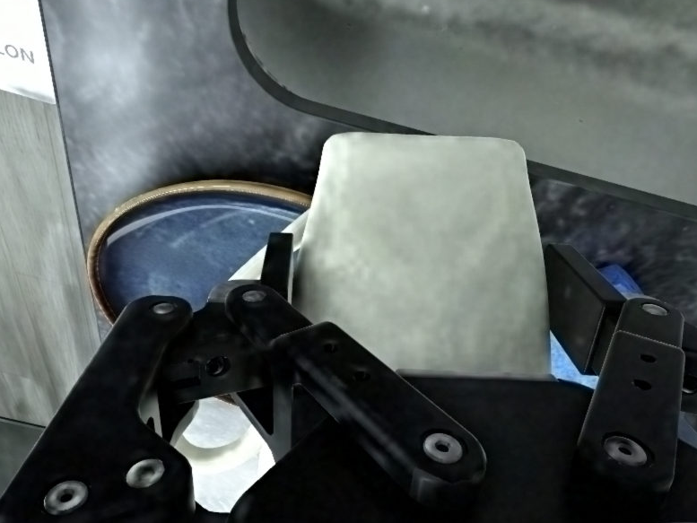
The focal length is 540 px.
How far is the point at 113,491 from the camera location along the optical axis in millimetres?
69

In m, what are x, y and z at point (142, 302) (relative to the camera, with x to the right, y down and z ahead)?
(-0.044, 0.009, 0.111)

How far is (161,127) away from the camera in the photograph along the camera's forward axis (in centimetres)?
27.0

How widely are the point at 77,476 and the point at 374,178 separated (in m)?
0.10

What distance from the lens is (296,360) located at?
0.303ft

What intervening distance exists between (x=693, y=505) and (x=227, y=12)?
0.23 metres

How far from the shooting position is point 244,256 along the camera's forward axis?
31.2cm

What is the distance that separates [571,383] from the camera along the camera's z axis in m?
0.10

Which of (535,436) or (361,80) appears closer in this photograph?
(535,436)

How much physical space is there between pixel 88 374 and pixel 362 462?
48 millimetres

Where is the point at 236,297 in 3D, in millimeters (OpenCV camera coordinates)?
(-24, 8, 116)

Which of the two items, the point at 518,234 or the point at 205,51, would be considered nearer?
the point at 518,234

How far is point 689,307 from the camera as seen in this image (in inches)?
12.36

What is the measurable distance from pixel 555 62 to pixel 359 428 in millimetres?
331

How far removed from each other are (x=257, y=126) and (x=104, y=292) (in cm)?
16.2

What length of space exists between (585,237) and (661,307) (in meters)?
0.17

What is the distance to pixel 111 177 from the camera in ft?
0.98

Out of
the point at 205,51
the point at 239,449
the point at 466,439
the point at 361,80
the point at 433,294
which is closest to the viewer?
the point at 466,439

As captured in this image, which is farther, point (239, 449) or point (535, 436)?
point (239, 449)

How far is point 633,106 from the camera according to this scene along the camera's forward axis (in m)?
0.34

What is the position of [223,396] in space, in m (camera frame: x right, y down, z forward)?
(-0.096, 0.104, 0.408)

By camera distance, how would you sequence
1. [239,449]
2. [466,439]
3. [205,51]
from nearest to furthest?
[466,439], [239,449], [205,51]

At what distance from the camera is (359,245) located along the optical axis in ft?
0.47
